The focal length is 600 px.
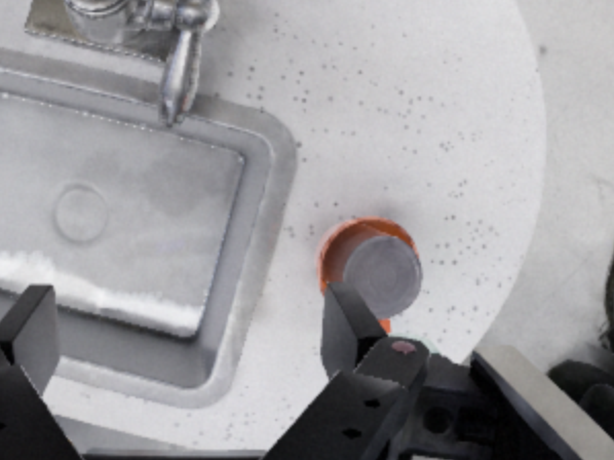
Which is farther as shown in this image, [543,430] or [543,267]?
[543,267]

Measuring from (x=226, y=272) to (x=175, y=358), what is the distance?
69 mm

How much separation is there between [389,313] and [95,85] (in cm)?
20.5

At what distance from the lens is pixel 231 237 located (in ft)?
1.304

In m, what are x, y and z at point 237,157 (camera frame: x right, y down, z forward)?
(-0.047, -0.050, 0.409)

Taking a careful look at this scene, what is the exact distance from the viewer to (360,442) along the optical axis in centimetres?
7.4

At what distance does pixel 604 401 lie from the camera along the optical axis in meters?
0.951

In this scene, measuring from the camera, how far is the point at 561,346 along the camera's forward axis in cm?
105.5

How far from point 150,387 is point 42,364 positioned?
23.1 centimetres

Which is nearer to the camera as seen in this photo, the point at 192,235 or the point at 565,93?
the point at 192,235

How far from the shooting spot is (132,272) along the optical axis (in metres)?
0.405

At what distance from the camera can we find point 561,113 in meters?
0.996

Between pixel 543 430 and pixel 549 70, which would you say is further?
pixel 549 70

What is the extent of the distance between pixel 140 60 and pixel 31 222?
0.149m

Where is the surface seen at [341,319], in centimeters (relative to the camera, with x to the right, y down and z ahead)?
(0.8, 2.0, 13.7)

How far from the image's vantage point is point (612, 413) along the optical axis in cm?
89.8

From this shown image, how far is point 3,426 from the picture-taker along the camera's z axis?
0.230 ft

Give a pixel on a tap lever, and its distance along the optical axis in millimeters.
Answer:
[185,54], 293 millimeters
